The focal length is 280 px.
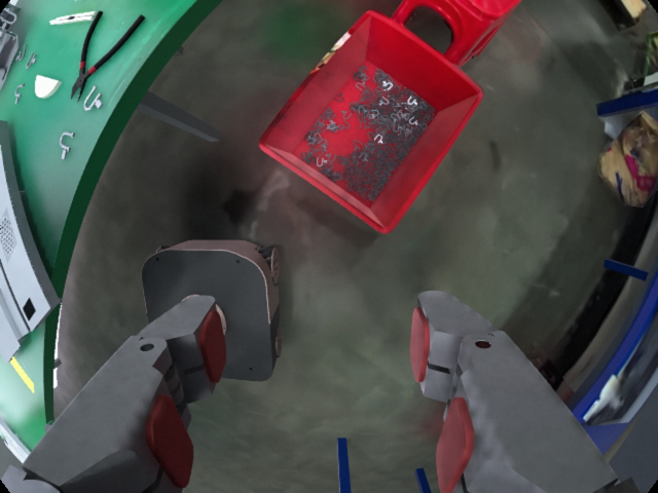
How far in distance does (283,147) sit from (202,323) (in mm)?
870

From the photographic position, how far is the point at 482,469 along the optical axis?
1.58 inches

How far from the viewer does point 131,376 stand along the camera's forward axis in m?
0.06

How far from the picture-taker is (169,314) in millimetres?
114

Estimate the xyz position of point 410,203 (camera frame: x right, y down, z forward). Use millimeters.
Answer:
(238, -124, 778)

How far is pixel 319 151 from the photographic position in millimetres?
1004

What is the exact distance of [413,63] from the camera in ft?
2.62

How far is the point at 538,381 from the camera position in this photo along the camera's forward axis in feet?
0.19

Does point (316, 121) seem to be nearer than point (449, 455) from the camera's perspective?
No

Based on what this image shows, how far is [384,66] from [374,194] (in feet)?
1.72

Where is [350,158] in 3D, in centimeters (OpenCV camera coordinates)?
(7.9, -33.0, 100.5)

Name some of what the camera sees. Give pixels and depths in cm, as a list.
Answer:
- red plastic bin [336,69]: 79.2 cm
- cutting pliers [83,78]: 22.6 cm

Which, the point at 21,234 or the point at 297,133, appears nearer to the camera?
the point at 21,234

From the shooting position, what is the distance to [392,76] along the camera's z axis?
945 mm

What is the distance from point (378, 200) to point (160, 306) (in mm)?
893

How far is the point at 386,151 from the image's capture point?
3.266ft

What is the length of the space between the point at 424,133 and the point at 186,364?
3.633 feet

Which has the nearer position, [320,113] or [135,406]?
[135,406]
